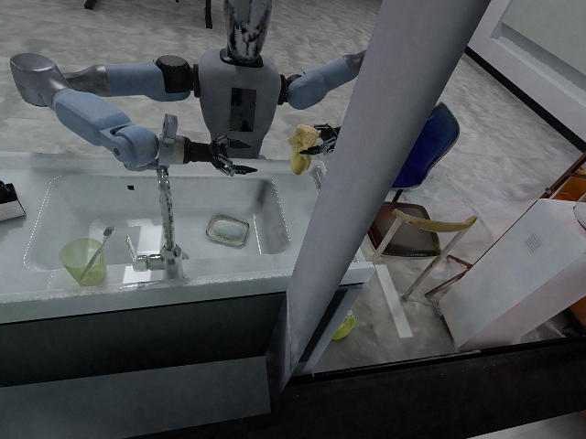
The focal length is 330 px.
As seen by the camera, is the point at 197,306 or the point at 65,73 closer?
the point at 197,306

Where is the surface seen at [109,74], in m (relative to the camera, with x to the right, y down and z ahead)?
(-0.512, -0.407, 0.968)

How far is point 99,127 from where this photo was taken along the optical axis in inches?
31.76

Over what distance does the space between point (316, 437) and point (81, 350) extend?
936 millimetres

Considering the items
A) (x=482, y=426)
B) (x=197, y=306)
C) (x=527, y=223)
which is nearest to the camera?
(x=197, y=306)

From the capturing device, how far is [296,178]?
1169mm

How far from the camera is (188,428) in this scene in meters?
1.279

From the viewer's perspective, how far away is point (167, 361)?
3.456 ft

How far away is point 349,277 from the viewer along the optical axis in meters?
0.896

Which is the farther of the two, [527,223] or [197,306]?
[527,223]

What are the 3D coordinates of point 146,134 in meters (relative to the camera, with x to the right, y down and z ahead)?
(-0.343, -0.199, 0.805)

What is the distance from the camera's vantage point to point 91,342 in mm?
870

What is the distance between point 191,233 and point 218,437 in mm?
799

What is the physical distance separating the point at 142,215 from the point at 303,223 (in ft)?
1.695

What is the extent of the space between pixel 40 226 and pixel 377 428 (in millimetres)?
1403

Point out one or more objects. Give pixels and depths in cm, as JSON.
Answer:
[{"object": "yellow folded cloth", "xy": [302, 137], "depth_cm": 92.8}, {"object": "wooden chair", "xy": [389, 231], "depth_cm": 138.8}, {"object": "chrome tap", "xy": [168, 254], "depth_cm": 72.8}, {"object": "wooden coat stand", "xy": [575, 165], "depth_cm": 126.3}, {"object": "water dispenser", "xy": [577, 264], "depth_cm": 113.4}, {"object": "soap dish", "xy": [244, 225], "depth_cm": 114.8}]

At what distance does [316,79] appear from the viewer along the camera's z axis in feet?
3.742

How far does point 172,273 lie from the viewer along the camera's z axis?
763mm
